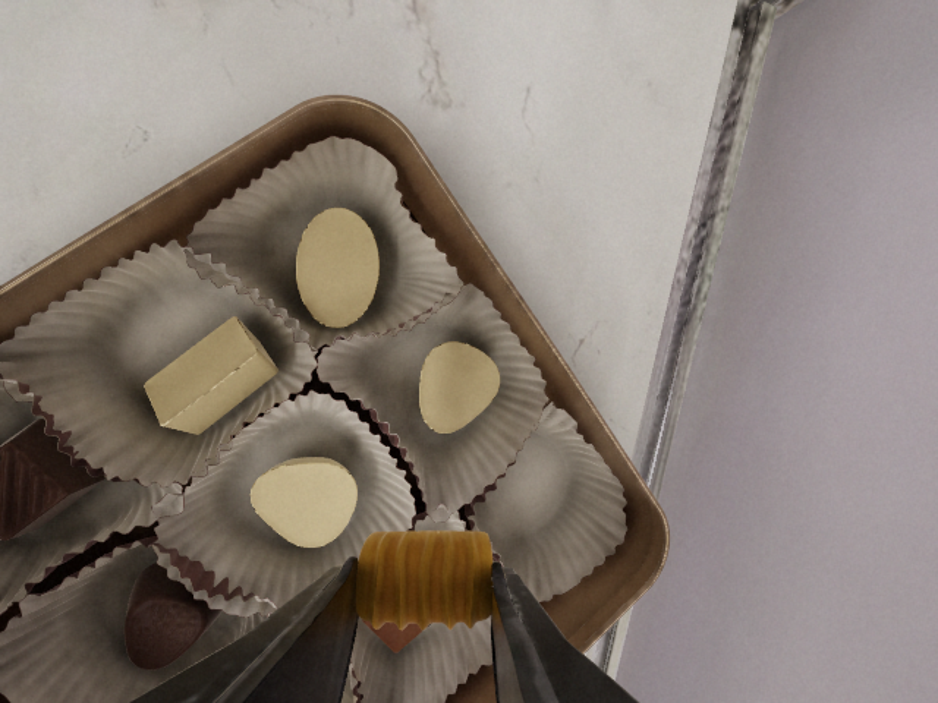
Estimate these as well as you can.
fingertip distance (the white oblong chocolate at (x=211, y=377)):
0.091 m.
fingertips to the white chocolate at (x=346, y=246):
0.105 m.
